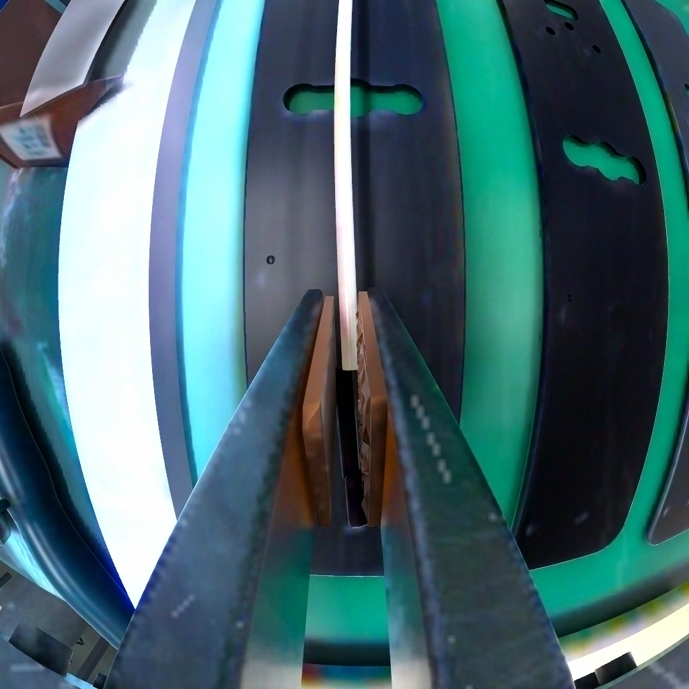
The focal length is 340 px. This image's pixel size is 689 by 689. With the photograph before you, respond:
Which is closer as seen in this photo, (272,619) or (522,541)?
(272,619)

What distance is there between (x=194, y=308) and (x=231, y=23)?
0.418 ft

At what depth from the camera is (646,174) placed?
0.317 feet

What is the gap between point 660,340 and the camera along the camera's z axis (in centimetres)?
10.6

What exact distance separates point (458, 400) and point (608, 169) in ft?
0.40

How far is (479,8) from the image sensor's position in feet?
0.31

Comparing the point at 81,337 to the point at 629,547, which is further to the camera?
the point at 629,547

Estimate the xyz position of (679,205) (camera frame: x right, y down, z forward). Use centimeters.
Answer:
(16.7, -6.9, 10.3)

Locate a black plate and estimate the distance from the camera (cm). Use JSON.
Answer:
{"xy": [601, 283], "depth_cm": 10.4}

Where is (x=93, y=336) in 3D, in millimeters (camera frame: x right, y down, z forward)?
(-88, -3, 98)

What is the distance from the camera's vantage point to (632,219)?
10.0cm

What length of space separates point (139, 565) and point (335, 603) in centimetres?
9.3

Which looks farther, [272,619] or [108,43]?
[108,43]

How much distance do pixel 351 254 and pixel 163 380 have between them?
0.256 feet

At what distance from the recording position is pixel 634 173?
10.2cm

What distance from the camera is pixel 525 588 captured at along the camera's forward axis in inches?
0.63

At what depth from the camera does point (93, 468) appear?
0.11 metres

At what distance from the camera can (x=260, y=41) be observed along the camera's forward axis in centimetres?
9.4
